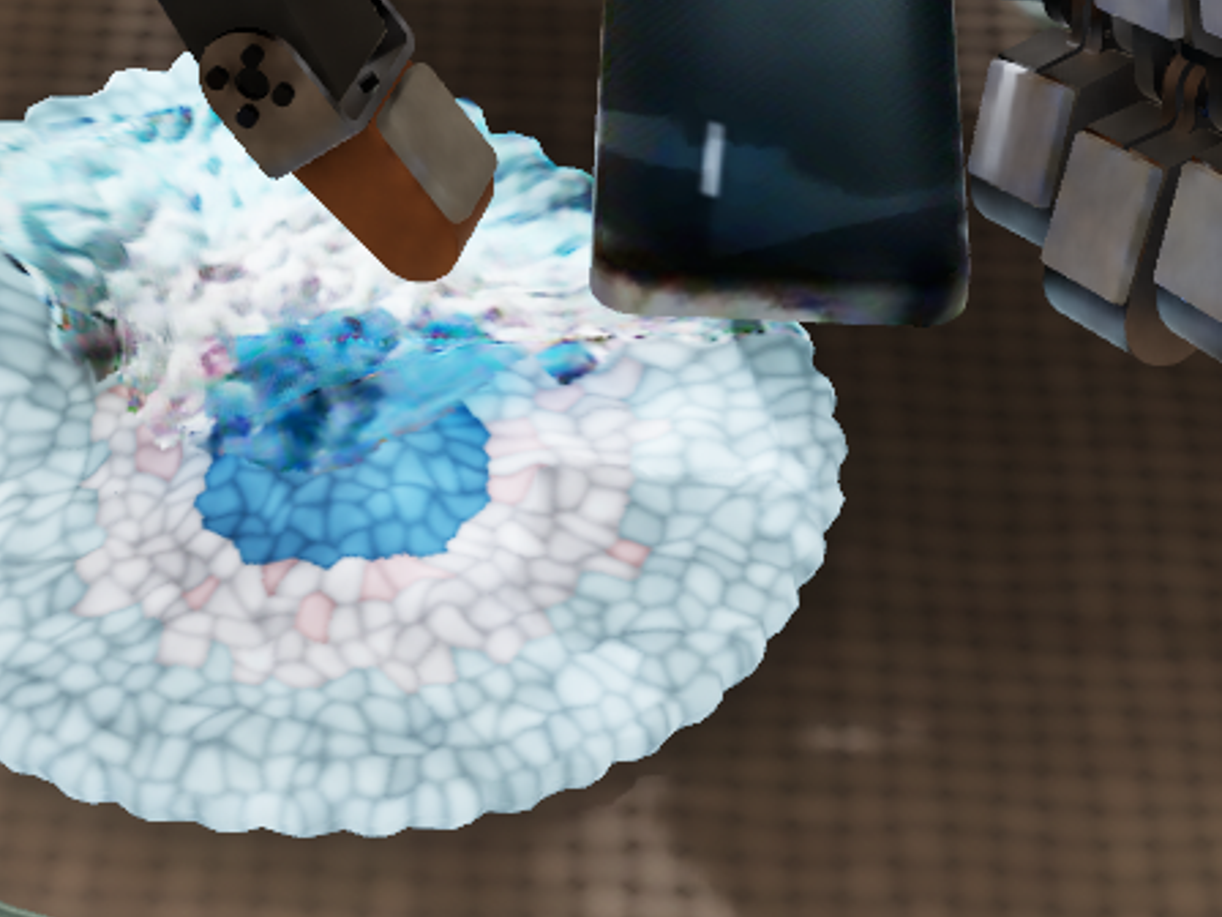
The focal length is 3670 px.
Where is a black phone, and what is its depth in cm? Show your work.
Location: (740, 178)
Edges: (600, 79), (959, 93)
Size in pixels = sqrt((959 - 600)^2 + (93 - 79)^2) = 359 px
Actual size ≈ 6.5 cm
Depth = focal length * actual size / size in pixels = 3670 * 6.5 / 359 = 66.4 cm
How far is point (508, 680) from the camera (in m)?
0.649
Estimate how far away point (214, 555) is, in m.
0.673
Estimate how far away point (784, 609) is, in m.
0.669
